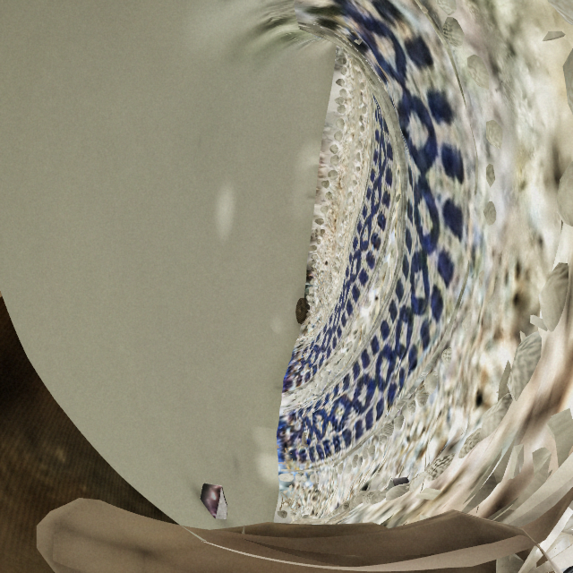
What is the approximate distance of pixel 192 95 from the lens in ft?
0.420

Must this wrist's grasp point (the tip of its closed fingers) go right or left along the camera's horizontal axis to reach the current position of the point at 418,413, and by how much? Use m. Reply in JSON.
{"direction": "right", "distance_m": 0.055}

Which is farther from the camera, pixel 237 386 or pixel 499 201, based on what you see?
pixel 237 386

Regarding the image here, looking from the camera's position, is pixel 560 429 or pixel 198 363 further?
pixel 198 363

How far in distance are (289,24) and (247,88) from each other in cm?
8.7

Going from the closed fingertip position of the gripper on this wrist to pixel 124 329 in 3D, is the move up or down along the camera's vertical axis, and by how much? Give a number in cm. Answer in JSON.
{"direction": "up", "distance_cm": 7.0}

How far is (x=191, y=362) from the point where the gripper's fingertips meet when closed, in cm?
12.1

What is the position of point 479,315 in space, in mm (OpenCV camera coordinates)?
(61, 9, 76)

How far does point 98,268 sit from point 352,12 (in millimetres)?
143

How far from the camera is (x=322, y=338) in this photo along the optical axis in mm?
421

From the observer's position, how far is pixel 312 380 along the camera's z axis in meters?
0.379

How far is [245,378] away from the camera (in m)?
0.372

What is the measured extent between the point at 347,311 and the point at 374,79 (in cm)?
23.8

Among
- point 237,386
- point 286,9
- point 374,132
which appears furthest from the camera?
point 237,386

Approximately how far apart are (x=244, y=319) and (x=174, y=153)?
0.265m

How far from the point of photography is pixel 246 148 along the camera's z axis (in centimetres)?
26.9

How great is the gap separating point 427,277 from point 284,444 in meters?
0.306

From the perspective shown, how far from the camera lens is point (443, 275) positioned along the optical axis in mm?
115

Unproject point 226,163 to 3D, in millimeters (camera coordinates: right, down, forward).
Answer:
(-53, -110, 236)

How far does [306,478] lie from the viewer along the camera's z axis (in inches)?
11.34

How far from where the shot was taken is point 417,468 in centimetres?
8.9

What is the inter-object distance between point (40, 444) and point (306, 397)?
315 mm

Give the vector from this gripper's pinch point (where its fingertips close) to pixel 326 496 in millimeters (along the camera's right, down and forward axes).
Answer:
(32, 128, 133)

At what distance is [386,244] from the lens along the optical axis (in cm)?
23.8

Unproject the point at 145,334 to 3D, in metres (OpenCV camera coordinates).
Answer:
(-0.061, 0.021, 0.112)

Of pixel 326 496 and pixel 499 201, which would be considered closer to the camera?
pixel 499 201

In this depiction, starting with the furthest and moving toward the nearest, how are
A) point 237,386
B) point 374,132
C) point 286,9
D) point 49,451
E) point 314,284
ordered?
point 314,284
point 237,386
point 374,132
point 49,451
point 286,9
